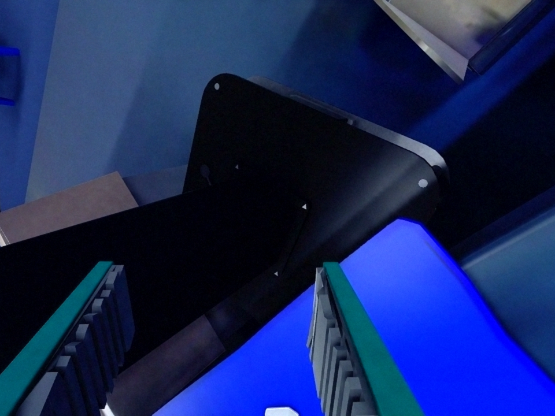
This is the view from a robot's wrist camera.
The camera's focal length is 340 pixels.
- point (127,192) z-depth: 89.7 cm
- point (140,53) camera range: 127.7 cm
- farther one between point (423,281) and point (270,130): point (270,130)
